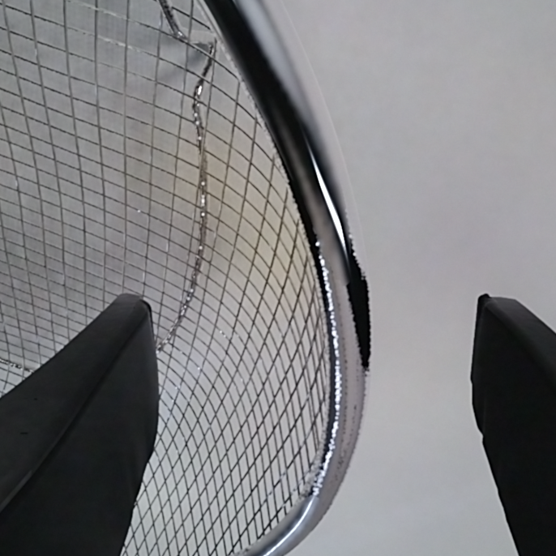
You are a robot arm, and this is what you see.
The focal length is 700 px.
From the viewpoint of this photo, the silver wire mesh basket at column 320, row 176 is 0.070 meters away.
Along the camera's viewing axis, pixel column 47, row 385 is 0.092 meters out.
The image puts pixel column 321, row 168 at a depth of 0.070 meters.
